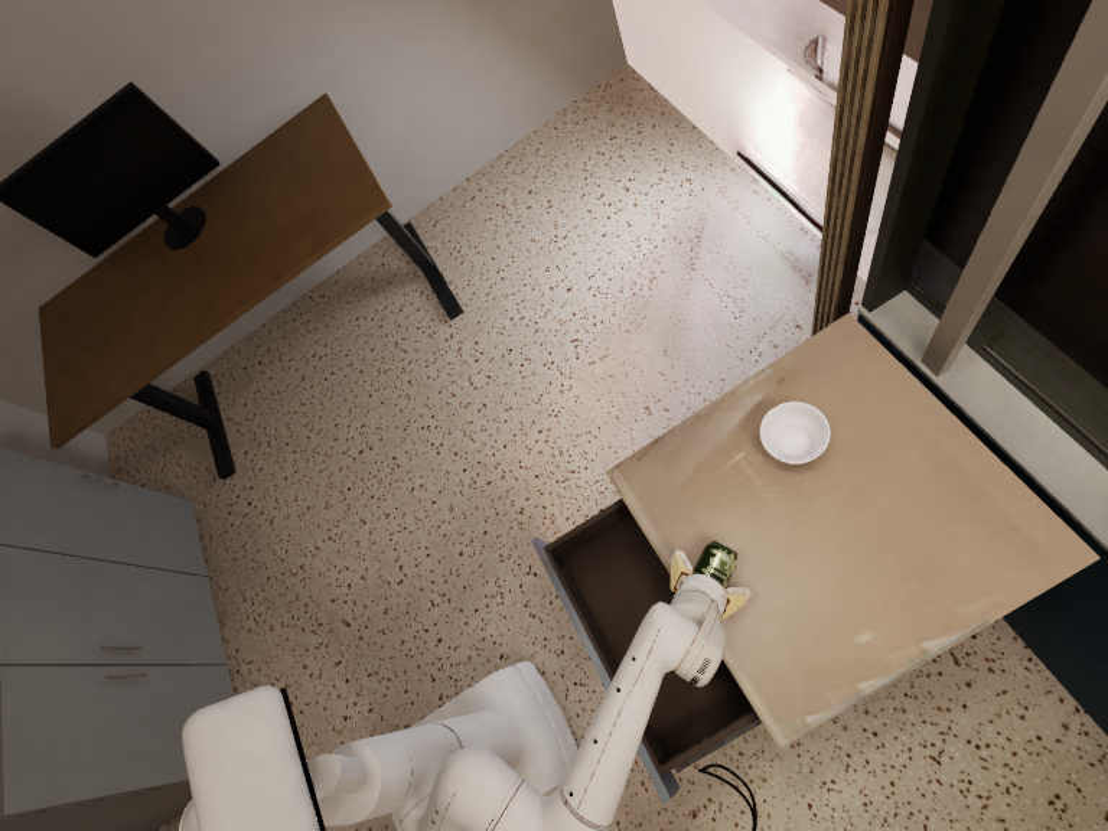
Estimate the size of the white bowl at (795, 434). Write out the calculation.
Real size ~ 11.8 cm
Edges: (794, 402), (794, 464)
Size in pixels = 464 - 402 = 62 px
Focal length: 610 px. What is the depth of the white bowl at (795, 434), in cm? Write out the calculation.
Depth = focal length * real size / size in pixels = 610 * 11.8 / 62 = 116.1 cm
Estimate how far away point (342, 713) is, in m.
2.214
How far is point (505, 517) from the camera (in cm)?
228.8
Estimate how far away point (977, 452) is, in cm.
109.3
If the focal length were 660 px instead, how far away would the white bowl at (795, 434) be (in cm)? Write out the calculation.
Depth = focal length * real size / size in pixels = 660 * 11.8 / 62 = 125.6 cm
